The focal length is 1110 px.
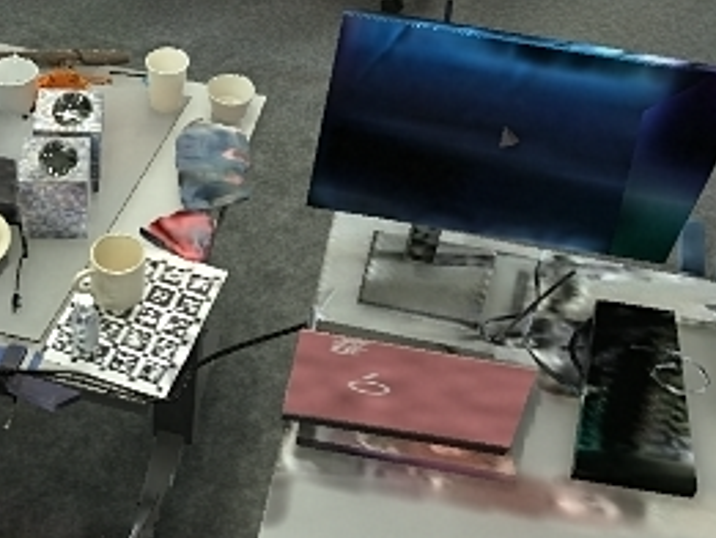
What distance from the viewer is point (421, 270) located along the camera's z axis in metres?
1.841

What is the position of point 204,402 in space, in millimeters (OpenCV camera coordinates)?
(-352, 305, 2517)

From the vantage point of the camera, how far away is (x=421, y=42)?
1494mm

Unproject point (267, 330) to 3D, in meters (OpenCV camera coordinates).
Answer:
(-0.221, 0.150, 2.691)

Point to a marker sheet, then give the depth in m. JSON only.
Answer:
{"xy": [160, 317], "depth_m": 1.707}

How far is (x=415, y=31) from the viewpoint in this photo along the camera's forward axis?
4.869ft

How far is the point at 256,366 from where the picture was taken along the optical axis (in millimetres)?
2611

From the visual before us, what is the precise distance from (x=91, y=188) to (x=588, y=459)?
2.958 ft

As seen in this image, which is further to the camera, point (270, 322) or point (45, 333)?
point (270, 322)

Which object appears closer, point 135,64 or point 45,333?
point 45,333

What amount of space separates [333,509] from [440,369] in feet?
0.905

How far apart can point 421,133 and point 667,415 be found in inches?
21.56

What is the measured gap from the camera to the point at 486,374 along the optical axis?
1675mm

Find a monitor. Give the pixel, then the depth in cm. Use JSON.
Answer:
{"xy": [489, 171], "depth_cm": 162.0}

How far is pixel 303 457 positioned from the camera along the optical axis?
157.6 cm

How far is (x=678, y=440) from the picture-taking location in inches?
65.84

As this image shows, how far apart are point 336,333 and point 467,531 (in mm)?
359

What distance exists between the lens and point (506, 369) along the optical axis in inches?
66.45
